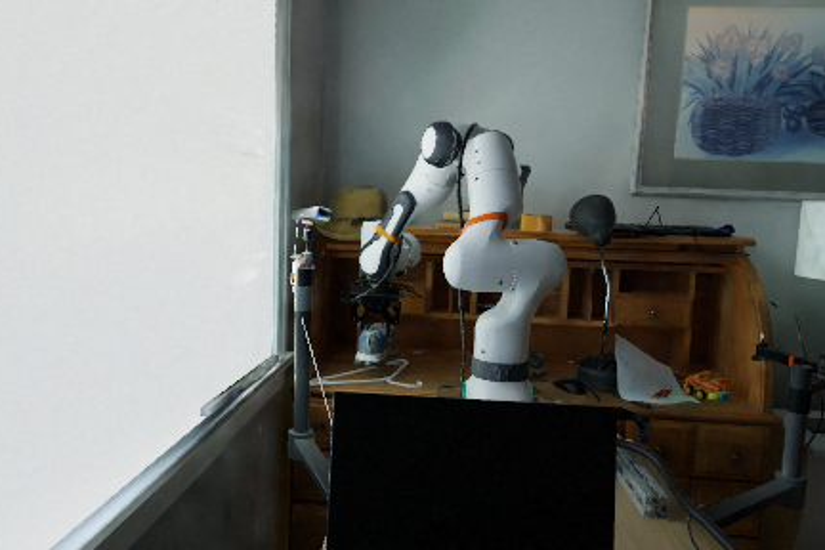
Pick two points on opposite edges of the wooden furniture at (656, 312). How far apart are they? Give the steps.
Physical size ≈ 21.5 cm
Edge pixels: (615, 311), (691, 314)
Size in the image = √((691 − 615)² + (314 − 311)²) = 76 px
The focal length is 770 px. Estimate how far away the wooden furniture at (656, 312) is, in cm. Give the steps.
Depth = focal length × physical size / size in the image = 770 × 21.5 / 76 = 217.8 cm
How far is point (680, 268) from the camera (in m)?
2.26
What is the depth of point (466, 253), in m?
1.52
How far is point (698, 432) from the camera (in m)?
1.95
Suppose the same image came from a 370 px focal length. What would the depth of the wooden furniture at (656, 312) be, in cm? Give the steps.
Depth = focal length × physical size / size in the image = 370 × 21.5 / 76 = 104.7 cm
